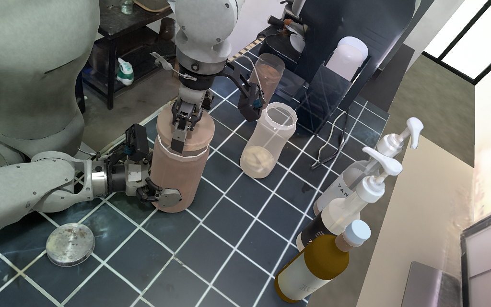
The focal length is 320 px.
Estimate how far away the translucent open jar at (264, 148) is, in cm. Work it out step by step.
Real size ≈ 21.4 cm
Edges: (251, 176), (286, 104)
Apparent size = √((286 − 251)² + (176 − 104)²) = 80 px
Distance from the camera = focal length × real size ÷ apparent size = 320 × 21.4 ÷ 80 = 85.6 cm
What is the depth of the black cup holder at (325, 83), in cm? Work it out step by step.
Real size ≈ 10.4 cm
Edges: (314, 76), (344, 96)
Apparent size = √((344 − 314)² + (96 − 76)²) = 36 px
Distance from the camera = focal length × real size ÷ apparent size = 320 × 10.4 ÷ 36 = 92.4 cm
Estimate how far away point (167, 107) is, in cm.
60.4
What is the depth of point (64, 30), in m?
0.603
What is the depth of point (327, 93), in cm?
94.6
